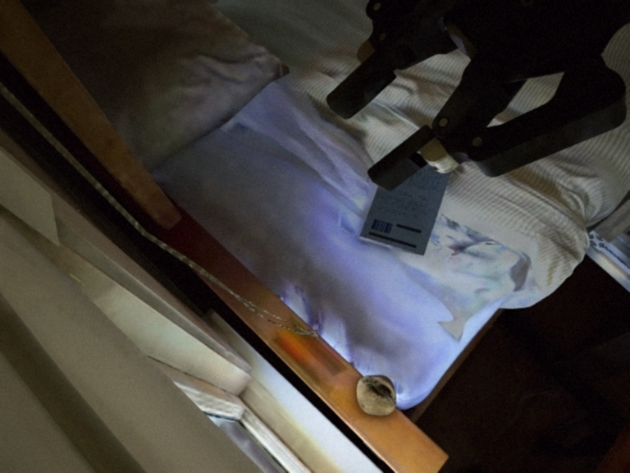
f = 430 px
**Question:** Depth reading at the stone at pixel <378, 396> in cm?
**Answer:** Looks like 59.3 cm.

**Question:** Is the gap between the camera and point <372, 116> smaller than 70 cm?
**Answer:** No.

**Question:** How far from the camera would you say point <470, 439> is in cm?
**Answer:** Around 138.1 cm.

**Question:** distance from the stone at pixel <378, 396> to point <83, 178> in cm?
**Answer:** That's roughly 173.2 cm.

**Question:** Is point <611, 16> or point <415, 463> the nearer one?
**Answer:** The closer one is point <611, 16>.

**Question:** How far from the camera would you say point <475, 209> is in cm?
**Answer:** The camera is 82.2 cm from point <475, 209>.

